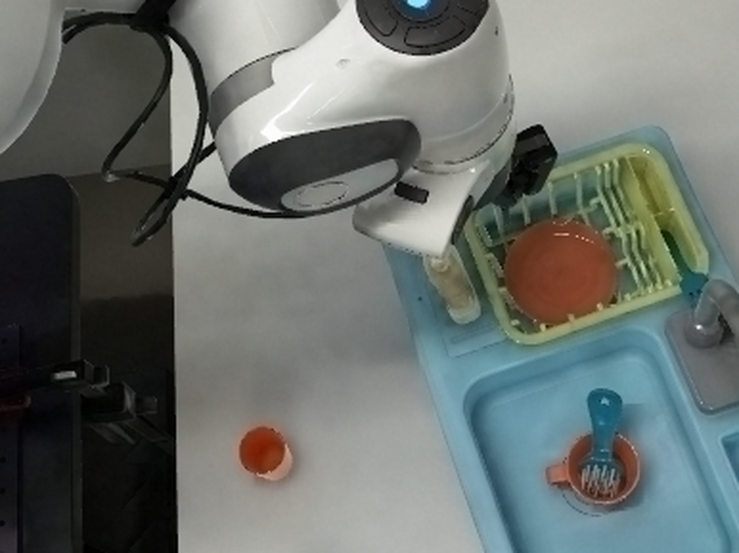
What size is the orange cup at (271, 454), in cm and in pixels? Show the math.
Real size: about 4.8 cm
Edges: (242, 440), (290, 464)
Apparent size = sqrt((290 - 242)^2 + (464 - 440)^2) = 54 px
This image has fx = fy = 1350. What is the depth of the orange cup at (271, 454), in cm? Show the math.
Depth = focal length * real size / apparent size = 1350 * 4.8 / 54 = 120.0 cm
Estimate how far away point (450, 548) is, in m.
1.152
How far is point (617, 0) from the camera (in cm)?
134.9
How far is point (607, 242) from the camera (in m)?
1.202
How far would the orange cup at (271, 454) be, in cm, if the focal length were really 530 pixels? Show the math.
Depth = focal length * real size / apparent size = 530 * 4.8 / 54 = 47.1 cm
